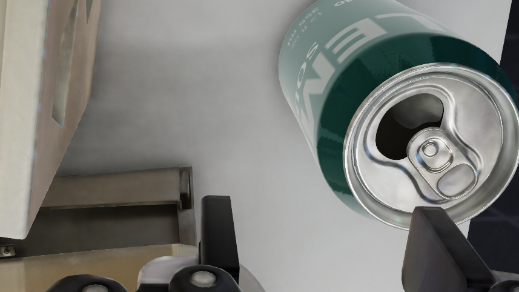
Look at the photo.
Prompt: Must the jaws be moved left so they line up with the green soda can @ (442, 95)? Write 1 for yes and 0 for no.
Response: 0

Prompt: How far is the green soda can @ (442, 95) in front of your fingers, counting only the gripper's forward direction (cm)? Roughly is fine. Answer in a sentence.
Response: Along where the gripper points, the separation between its tips and the green soda can @ (442, 95) is 5 centimetres.

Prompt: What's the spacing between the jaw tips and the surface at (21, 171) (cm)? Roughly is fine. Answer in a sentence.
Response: The separation between the fingertips and the surface at (21, 171) measures 8 centimetres.

